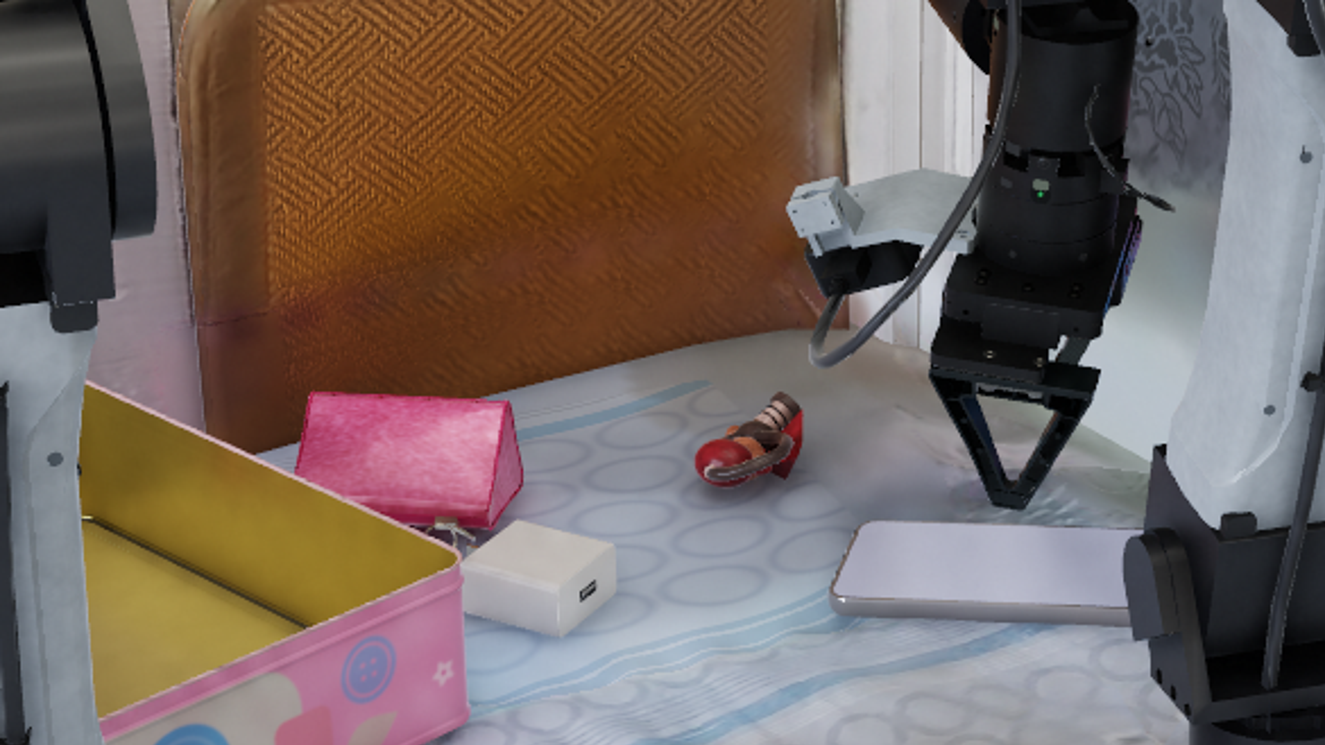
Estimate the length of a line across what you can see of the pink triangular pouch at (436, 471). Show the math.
Real size ≈ 10.4 cm
Edges: (296, 465), (523, 475)
Size in pixels = √((523 - 296)² + (475 - 465)²) = 227 px
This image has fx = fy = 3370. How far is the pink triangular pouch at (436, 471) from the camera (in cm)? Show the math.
Depth = focal length · real size / size in pixels = 3370 · 10.4 / 227 = 154.4 cm
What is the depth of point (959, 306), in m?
1.351
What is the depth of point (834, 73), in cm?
171.2
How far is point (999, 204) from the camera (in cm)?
135.4
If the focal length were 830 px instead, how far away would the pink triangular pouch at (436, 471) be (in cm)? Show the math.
Depth = focal length · real size / size in pixels = 830 · 10.4 / 227 = 38.0 cm
